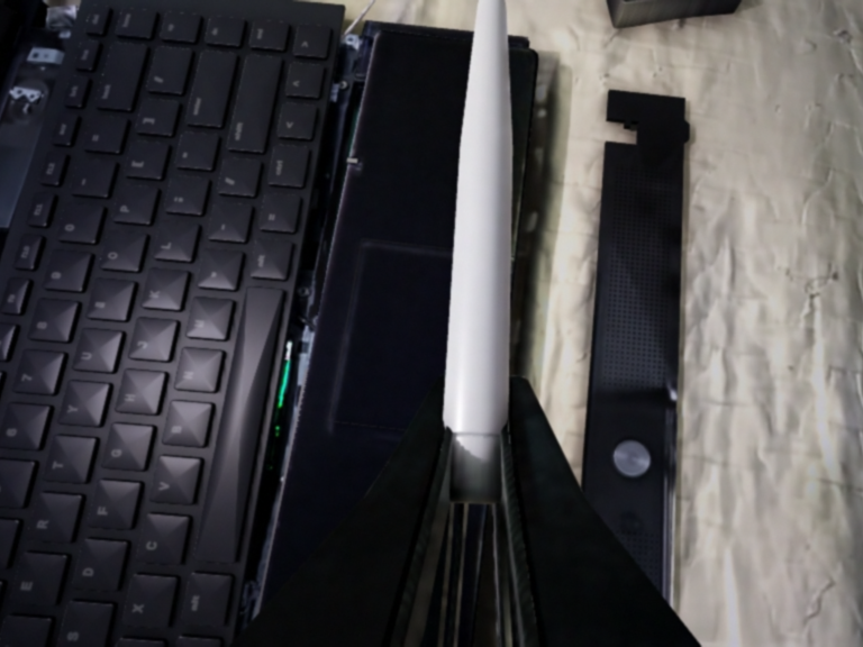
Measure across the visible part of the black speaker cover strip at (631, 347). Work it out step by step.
Physical size ≈ 3.8 cm
Edge pixels: (591, 346), (678, 350)
Apparent size = √((678 - 591)² + (350 - 346)²) = 87 px
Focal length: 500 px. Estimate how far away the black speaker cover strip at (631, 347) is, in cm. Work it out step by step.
Depth = focal length · physical size / apparent size = 500 · 3.8 / 87 = 21.8 cm
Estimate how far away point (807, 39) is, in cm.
25.4
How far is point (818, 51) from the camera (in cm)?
25.3
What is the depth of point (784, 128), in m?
0.243
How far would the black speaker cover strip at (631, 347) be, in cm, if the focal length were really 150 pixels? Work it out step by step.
Depth = focal length · physical size / apparent size = 150 · 3.8 / 87 = 6.6 cm
